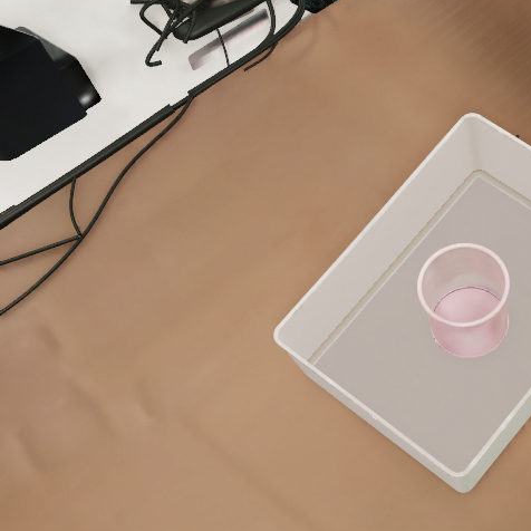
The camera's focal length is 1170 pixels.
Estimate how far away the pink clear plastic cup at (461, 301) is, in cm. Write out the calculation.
True span ≈ 8.6 cm
Endpoints: (419, 301), (507, 301)
Span in pixels = 507 - 419 = 88 px
Distance = focal length × true span / span in pixels = 1170 × 8.6 / 88 = 114.3 cm
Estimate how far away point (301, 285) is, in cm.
128.7
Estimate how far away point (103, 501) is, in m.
1.218
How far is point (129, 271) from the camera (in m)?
1.328
